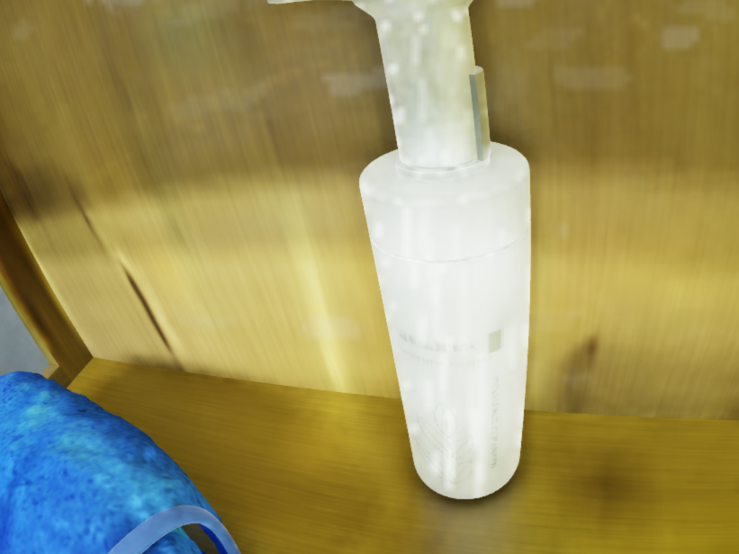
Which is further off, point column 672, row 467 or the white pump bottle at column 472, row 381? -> Point column 672, row 467
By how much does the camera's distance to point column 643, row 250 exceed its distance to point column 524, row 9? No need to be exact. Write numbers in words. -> Three centimetres
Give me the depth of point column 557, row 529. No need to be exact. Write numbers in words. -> Seventeen centimetres
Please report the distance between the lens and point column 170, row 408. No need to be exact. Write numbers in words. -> Twenty-seven centimetres
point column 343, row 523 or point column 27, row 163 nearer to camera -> Point column 343, row 523
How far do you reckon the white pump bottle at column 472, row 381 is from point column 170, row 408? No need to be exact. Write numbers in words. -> Twenty centimetres
